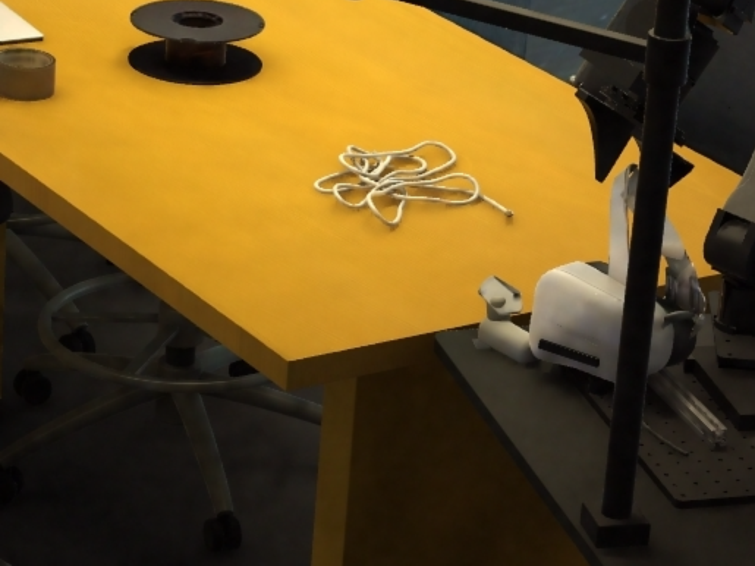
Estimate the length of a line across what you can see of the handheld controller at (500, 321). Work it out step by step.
Actual span ~ 10.3 cm
Edges: (489, 277), (510, 357)
Span in the image = sqrt((510 - 489)**2 + (357 - 277)**2) = 83 px
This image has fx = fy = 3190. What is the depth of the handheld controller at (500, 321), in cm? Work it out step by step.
Distance from the camera = focal length * actual span / span in the image = 3190 * 10.3 / 83 = 395.9 cm
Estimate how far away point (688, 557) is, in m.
3.38
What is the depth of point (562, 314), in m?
3.72
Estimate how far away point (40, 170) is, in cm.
427.4
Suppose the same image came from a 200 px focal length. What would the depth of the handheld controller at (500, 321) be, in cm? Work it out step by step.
Distance from the camera = focal length * actual span / span in the image = 200 * 10.3 / 83 = 24.8 cm
